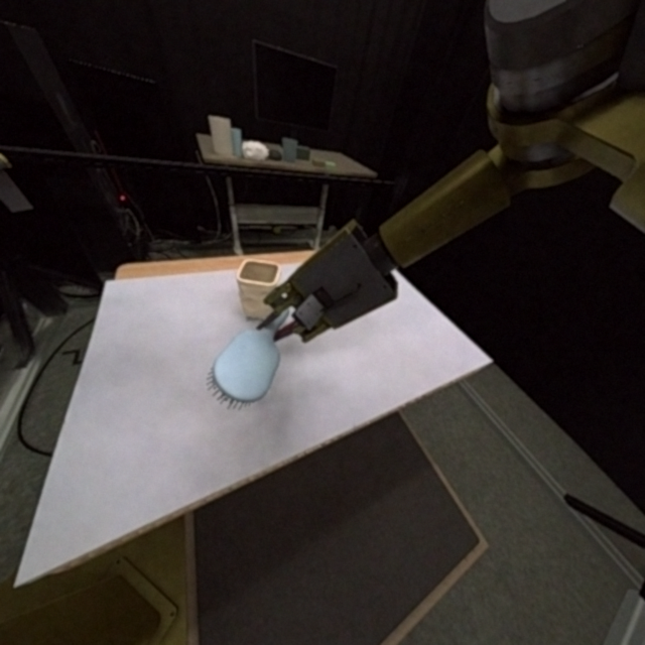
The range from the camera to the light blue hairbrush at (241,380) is 22.6 cm.
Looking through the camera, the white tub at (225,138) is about 107.8 cm away.
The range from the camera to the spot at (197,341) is 41.4 cm.
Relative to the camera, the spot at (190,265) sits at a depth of 59.5 cm.
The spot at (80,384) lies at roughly 32.7 cm from the camera.
